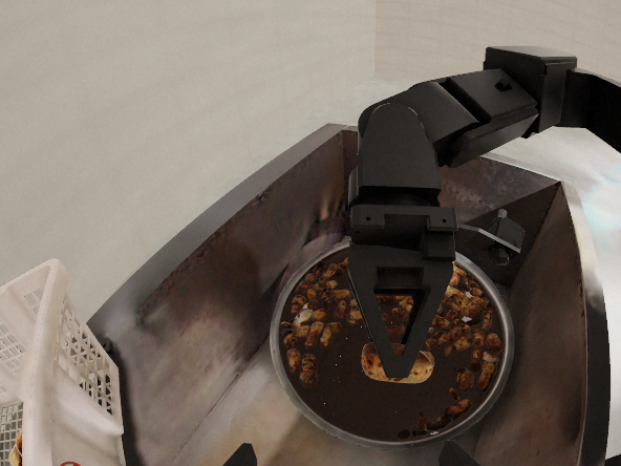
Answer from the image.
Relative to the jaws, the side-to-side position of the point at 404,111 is two inches right.
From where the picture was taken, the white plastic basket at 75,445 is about five inches away.
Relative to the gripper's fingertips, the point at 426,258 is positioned two inches right, two inches up and four inches forward.
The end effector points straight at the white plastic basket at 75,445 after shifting nine inches left and four inches down.
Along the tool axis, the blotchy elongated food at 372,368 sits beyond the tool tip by three inches.
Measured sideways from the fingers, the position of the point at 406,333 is two inches right.
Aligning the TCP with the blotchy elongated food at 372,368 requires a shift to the right.
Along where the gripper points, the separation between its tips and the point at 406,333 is four inches.
